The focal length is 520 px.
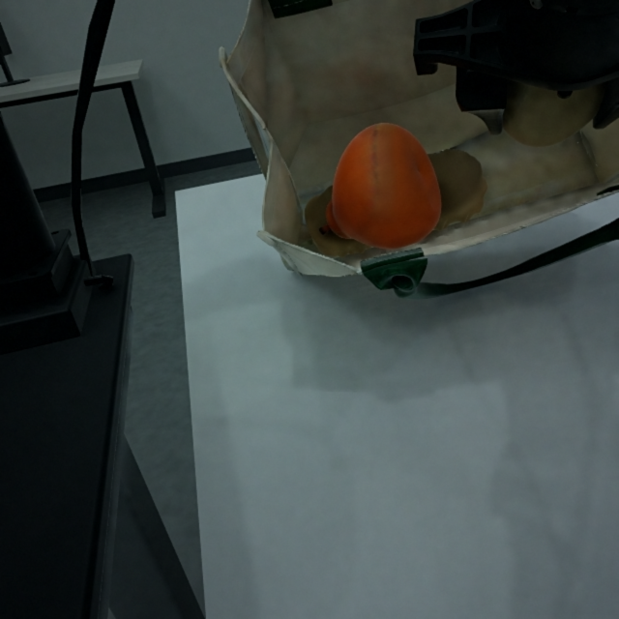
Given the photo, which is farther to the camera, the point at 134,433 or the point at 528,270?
the point at 134,433

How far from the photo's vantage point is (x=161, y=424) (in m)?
1.46

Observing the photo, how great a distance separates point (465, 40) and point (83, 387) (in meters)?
0.26

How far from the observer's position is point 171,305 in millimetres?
2026

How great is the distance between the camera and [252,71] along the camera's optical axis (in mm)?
346

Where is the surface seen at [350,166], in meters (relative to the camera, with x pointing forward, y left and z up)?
(0.342, -0.027, 0.093)

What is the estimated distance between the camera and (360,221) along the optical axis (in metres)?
0.35

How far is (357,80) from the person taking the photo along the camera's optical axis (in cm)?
39.1

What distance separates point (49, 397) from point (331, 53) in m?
0.28

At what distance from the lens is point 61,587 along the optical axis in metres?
0.18

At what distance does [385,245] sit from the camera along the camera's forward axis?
1.203 ft

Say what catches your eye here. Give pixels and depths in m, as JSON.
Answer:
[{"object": "orange", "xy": [384, 202], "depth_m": 0.334}]

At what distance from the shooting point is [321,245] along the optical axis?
425 mm

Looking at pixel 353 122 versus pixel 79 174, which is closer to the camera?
pixel 79 174

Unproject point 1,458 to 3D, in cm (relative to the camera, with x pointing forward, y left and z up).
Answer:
(23.4, 13.8, -6.7)

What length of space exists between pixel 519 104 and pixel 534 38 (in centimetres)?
7.9

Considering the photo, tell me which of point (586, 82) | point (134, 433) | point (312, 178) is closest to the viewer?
point (586, 82)
